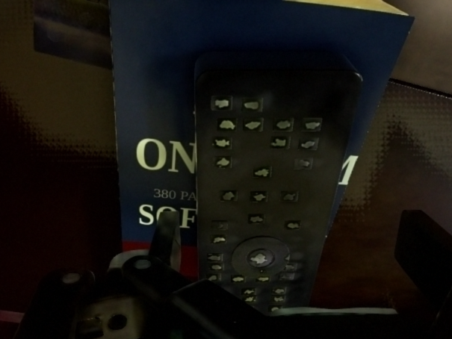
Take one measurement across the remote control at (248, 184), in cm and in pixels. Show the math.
Actual size ≈ 5.7 cm
Opposite edges: (196, 184), (338, 184)
Apparent size = 338 - 196 = 142 px
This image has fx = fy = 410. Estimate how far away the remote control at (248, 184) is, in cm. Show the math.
Depth = focal length × actual size / apparent size = 410 × 5.7 / 142 = 16.5 cm
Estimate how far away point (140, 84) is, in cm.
16.1
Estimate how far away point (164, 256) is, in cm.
12.5
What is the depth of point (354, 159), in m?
0.186
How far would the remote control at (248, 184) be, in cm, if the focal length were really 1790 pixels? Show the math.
Depth = focal length × actual size / apparent size = 1790 × 5.7 / 142 = 71.9 cm
